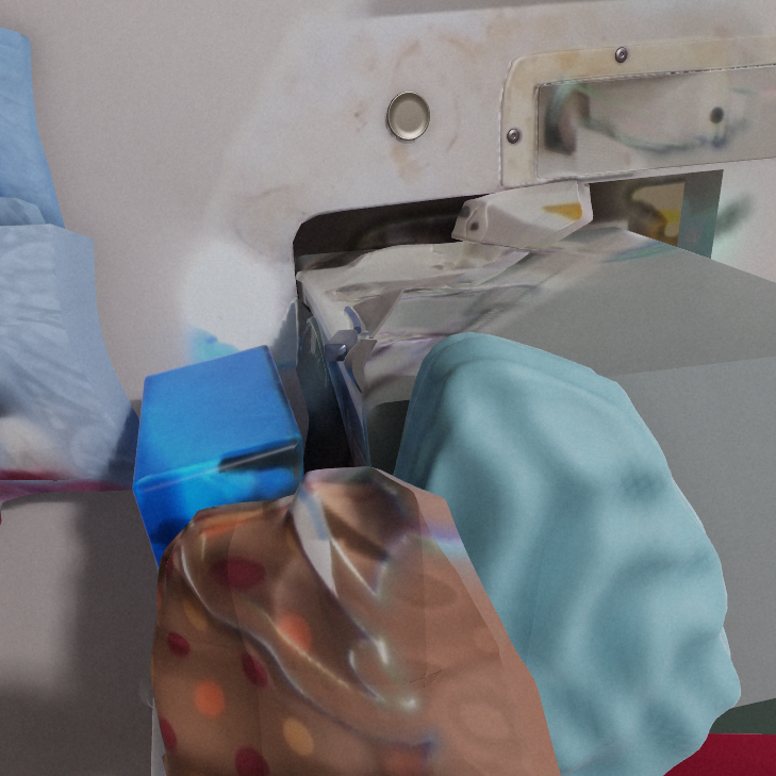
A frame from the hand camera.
Quick check: width of the round metal disc?
A. 127 mm
B. 24 mm
C. 73 mm
D. 42 mm
B. 24 mm
Give the depth of the round metal disc relative to the camera.
A. 228 mm
B. 421 mm
B. 421 mm
Report the depth value at the brown polka dot cloth seen at (269, 641).
A. 210 mm
B. 361 mm
A. 210 mm
